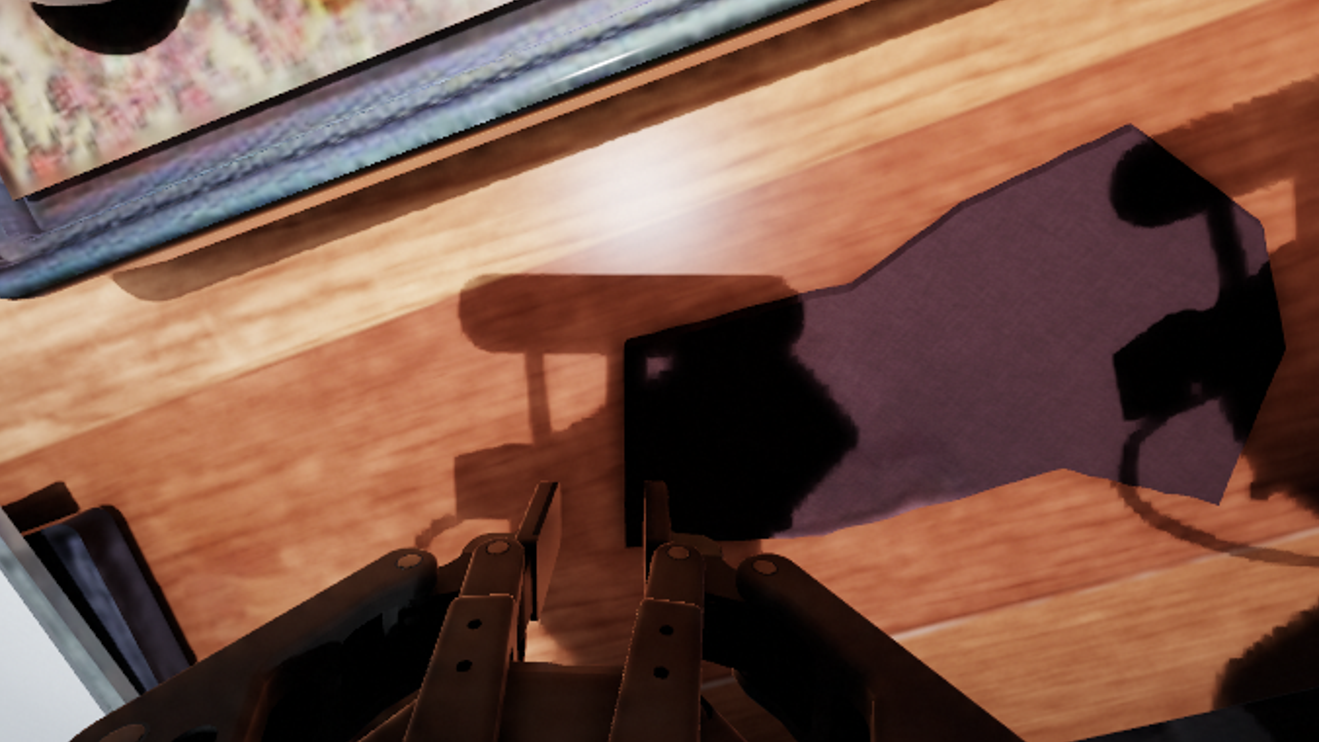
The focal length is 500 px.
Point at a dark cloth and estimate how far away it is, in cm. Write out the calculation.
Pixel: (783, 414)
Edge pixels: (624, 357), (1277, 306)
Apparent size = √((1277 − 624)² + (357 − 306)²) = 655 px
True size ≈ 25.0 cm
Distance from the camera = focal length × true size ÷ apparent size = 500 × 25.0 ÷ 655 = 19.1 cm
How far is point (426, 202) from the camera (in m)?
0.20
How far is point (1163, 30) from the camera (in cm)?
18.0
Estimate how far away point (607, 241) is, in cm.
20.2
